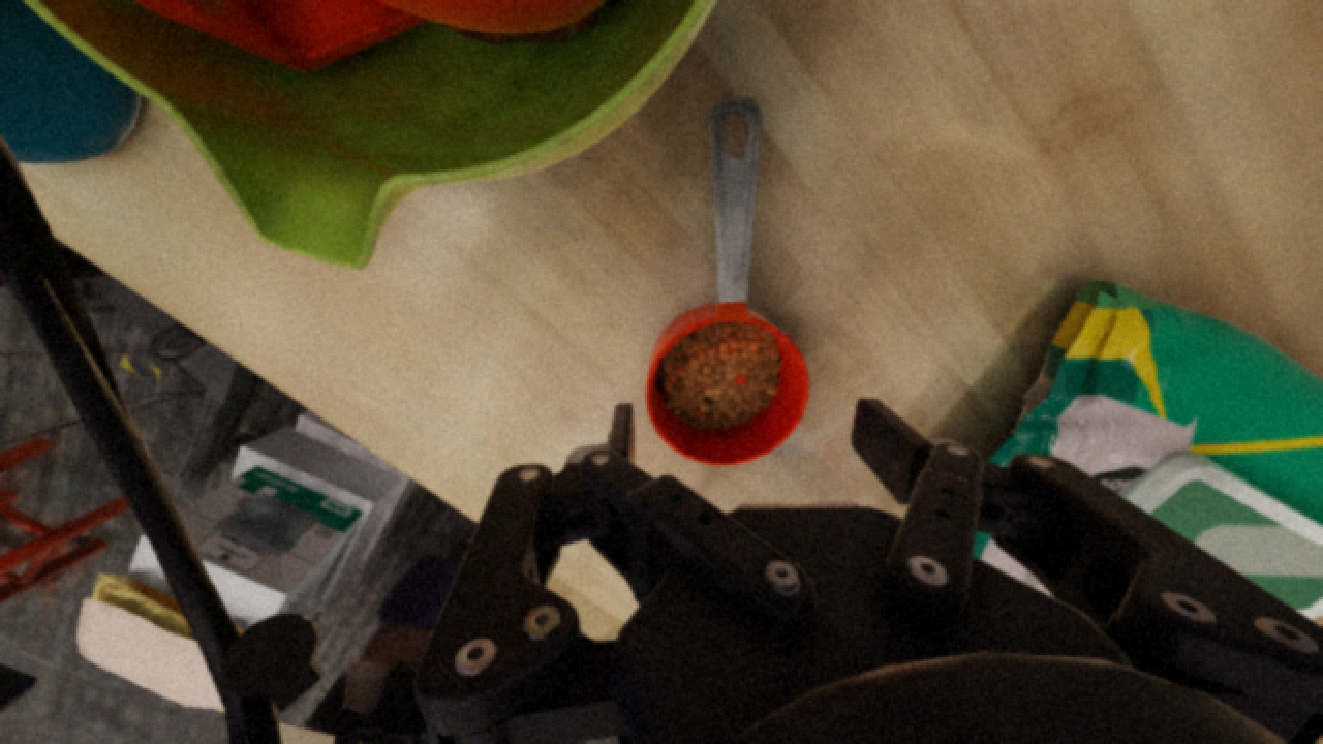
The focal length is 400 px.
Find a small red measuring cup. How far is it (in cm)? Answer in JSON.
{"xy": [718, 397], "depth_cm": 21.1}
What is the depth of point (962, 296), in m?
0.20
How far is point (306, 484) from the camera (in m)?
1.06
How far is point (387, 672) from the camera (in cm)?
108.6
